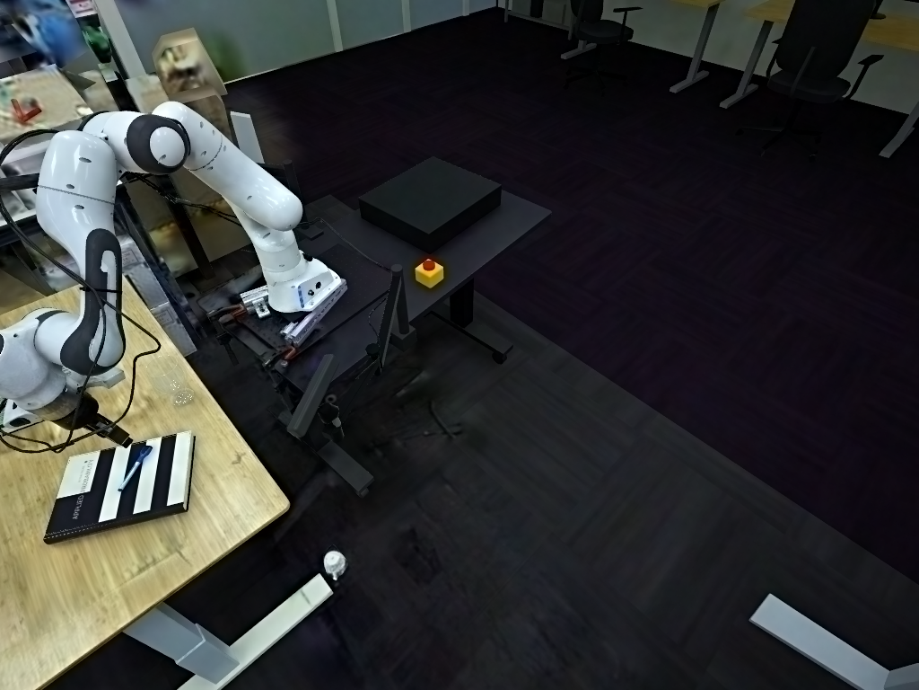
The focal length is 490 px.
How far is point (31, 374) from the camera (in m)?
0.84
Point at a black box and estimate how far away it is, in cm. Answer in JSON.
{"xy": [431, 194], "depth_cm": 183.8}
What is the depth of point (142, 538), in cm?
109.3
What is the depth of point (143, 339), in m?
1.51
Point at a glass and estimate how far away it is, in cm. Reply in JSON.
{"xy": [168, 379], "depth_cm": 125.2}
